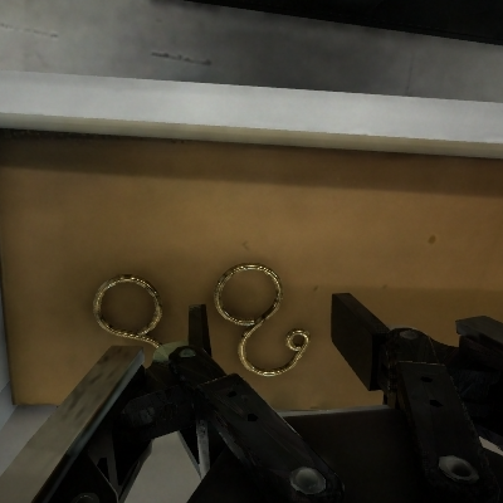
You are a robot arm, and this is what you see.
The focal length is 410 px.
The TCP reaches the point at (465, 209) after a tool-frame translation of 4.1 inches right, 1.5 inches up and 1.6 inches forward.
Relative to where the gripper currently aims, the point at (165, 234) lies 1.7 inches left and 1.0 inches up.
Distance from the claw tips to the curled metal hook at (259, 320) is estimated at 1.9 inches.
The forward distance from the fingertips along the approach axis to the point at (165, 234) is 1.7 inches.
